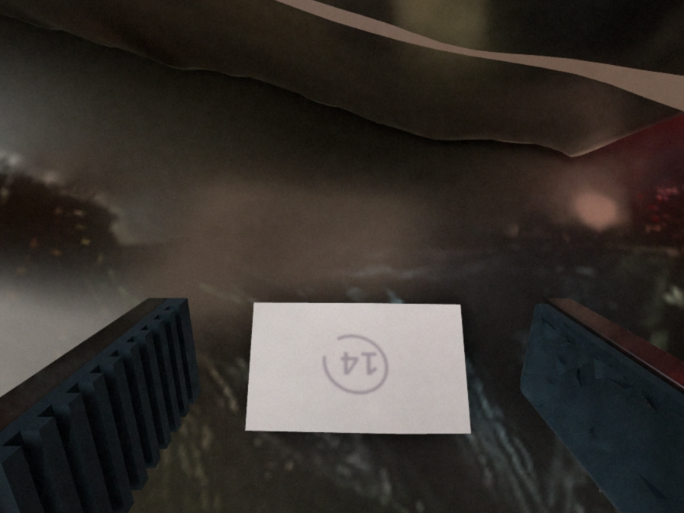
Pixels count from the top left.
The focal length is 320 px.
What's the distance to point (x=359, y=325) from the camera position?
0.091 metres
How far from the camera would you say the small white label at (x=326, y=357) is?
0.089 metres
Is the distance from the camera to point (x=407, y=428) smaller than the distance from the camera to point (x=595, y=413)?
no
